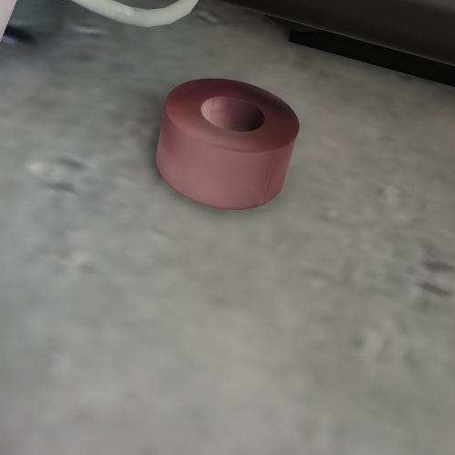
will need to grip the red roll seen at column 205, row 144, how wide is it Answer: 81 millimeters
